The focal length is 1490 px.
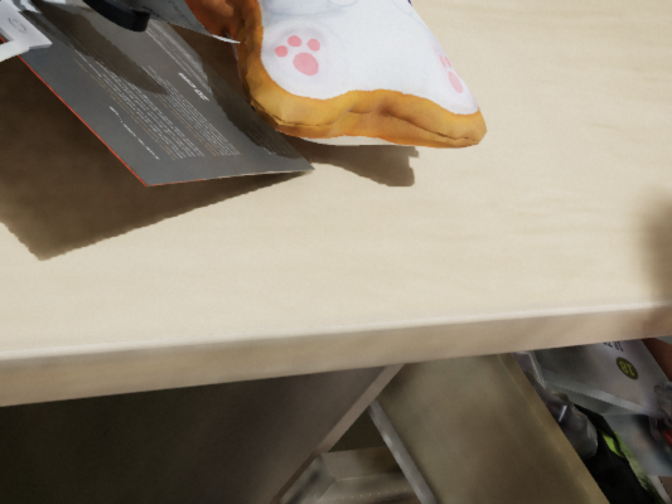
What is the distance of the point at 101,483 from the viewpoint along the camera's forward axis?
97.8 centimetres

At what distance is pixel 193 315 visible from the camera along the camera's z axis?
0.458 meters

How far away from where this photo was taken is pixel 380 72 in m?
0.527

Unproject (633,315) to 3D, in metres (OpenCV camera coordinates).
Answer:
(0.125, 0.027, 0.627)

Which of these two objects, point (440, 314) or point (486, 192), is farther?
point (486, 192)

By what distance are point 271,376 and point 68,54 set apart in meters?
0.127

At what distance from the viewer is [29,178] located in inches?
18.17

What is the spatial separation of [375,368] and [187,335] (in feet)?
1.178

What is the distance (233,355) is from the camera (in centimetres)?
47.1

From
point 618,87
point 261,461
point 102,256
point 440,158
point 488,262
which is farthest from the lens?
point 261,461

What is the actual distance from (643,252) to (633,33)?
0.230 m

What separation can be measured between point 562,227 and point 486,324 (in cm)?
9.7

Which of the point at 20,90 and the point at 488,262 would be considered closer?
the point at 20,90

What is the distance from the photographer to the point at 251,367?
483mm

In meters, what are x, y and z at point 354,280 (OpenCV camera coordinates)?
(0.007, 0.010, 0.520)

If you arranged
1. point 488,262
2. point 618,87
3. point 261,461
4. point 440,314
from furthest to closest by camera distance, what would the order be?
point 261,461 → point 618,87 → point 488,262 → point 440,314

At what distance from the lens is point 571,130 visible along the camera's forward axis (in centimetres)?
70.8

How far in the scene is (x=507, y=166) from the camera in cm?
64.4

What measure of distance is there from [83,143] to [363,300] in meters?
0.109

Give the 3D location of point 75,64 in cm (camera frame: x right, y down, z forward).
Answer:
(-7.7, -5.5, 44.0)

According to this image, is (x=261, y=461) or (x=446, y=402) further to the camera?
(x=261, y=461)

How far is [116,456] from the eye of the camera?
3.172 feet

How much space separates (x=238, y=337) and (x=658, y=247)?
27.2 cm
